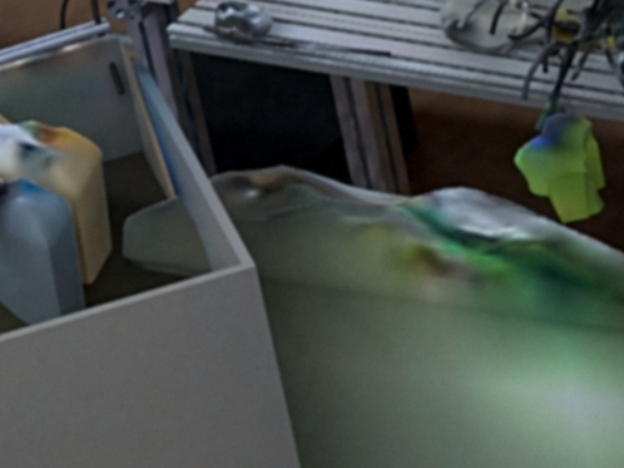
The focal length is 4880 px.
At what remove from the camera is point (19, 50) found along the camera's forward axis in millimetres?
4663

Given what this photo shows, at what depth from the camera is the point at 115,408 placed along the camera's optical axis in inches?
168.24

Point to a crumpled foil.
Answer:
[251, 15]

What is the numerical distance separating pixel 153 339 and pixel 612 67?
484 mm

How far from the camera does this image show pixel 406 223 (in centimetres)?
440.8

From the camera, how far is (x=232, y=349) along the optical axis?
4.279 metres

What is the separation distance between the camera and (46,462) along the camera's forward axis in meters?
4.279

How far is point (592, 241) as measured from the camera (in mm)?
4354

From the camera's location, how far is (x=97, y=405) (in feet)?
13.999

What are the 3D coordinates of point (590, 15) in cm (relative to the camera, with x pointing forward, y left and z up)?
(440.4, -25.2, 19.7)

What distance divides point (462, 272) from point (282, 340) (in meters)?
0.224

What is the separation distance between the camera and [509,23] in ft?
14.666

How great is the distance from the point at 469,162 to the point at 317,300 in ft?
4.313

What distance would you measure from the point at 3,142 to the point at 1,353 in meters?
0.354

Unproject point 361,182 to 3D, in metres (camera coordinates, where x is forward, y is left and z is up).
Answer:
(4.845, -0.049, 0.051)

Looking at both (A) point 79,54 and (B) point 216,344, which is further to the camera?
(A) point 79,54
